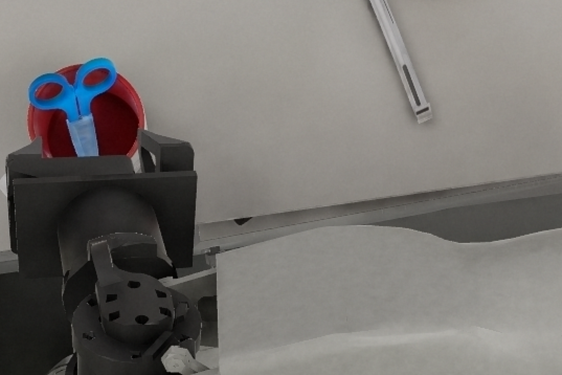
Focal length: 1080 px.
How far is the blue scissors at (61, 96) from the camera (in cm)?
73.7
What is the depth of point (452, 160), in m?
0.88
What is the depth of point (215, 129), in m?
0.85
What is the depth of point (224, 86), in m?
0.86
